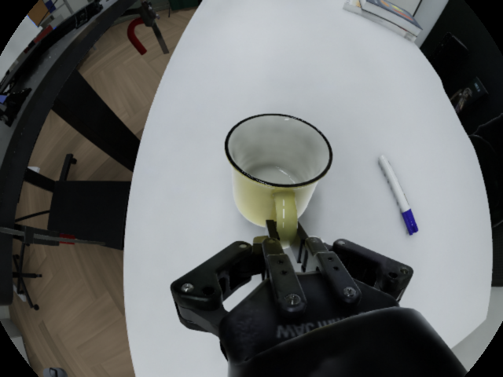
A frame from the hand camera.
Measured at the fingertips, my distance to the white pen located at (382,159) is 208 mm.
